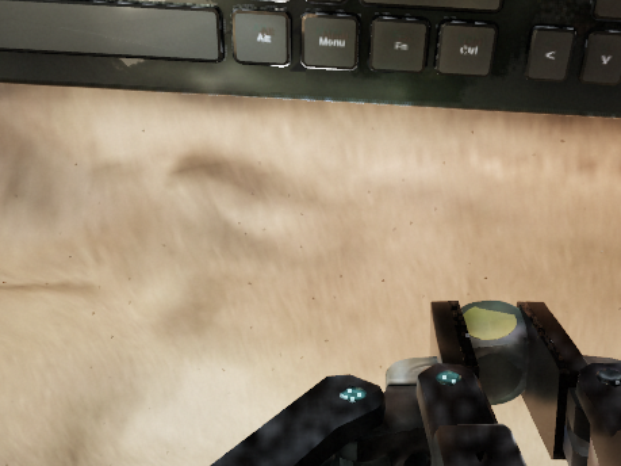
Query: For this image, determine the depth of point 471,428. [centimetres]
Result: 10
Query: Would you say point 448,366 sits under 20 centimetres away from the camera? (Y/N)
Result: Y
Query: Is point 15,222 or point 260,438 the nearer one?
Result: point 260,438
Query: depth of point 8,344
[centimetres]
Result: 32
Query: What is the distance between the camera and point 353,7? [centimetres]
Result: 22
